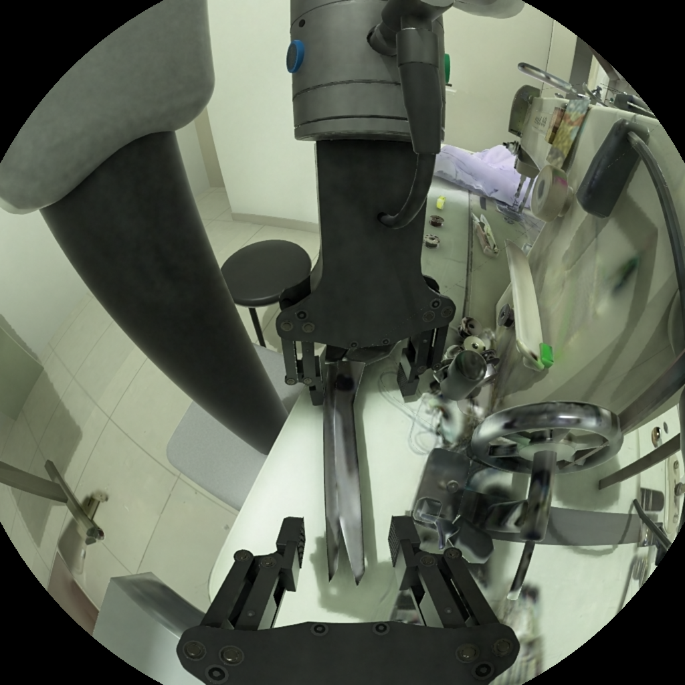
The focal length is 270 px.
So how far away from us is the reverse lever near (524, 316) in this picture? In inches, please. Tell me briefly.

The reverse lever near (524, 316) appears at a camera distance of 4.8 inches.

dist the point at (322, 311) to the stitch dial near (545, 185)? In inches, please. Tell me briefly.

The Euclidean distance from the point at (322, 311) to the stitch dial near (545, 185) measures 6.7 inches.

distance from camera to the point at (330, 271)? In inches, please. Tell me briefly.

The camera sees the point at (330, 271) at a depth of 4.2 inches.

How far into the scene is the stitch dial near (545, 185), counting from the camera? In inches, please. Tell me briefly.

The stitch dial near (545, 185) appears at a camera distance of 4.7 inches.

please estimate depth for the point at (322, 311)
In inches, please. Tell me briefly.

Seen from the camera, the point at (322, 311) lies at a depth of 4.7 inches.

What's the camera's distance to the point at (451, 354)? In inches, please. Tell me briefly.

Seen from the camera, the point at (451, 354) lies at a depth of 7.8 inches.

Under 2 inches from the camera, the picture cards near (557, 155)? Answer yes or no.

No.

